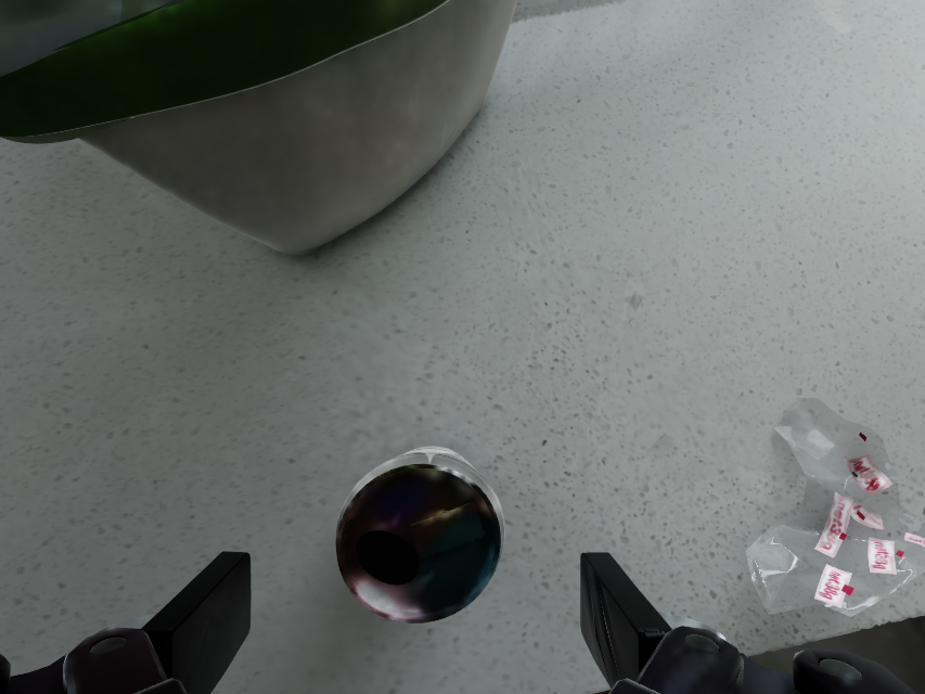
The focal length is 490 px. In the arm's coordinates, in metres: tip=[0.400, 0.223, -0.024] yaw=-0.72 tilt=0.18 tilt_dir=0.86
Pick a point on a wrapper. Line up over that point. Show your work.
Wrapper: at (793, 560)
Where the gripper would land: (418, 553)
Gap right in the image ≈ 0.208 m
Gap up in the image ≈ -0.033 m
Image right, in the arm's axes = (cos(yaw), sin(yaw)) = (cos(-0.72), sin(-0.72)) = (0.752, -0.659)
Image up, in the arm's axes = (-sin(yaw), cos(yaw)) = (0.659, 0.752)
Move = gap right × image right + gap up × image up = 0.208 × (0.752, -0.659) + (-0.033) × (0.659, 0.752) = (0.135, -0.162) m
Goal = tip + move = (0.400, 0.223) + (0.135, -0.162) = (0.535, 0.061) m
Length of the move = √(0.135² + (-0.162)²) = 0.211 m
Lined up before moving (within 0.02 m)? 0.211 ≥ 0.02, so no
